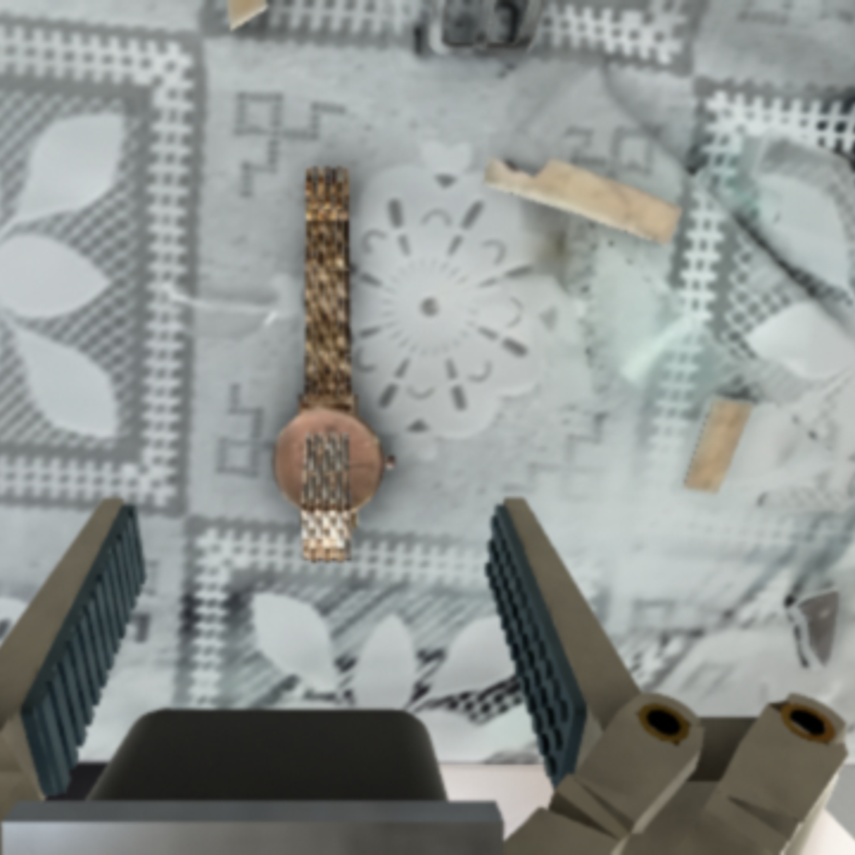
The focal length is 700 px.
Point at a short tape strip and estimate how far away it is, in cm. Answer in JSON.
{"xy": [725, 426], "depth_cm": 21.3}
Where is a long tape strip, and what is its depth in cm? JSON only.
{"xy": [587, 198], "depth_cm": 20.0}
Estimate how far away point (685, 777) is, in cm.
8.6
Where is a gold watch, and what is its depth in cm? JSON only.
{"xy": [328, 464], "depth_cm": 18.9}
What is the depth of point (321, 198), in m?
0.198
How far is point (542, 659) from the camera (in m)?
0.113
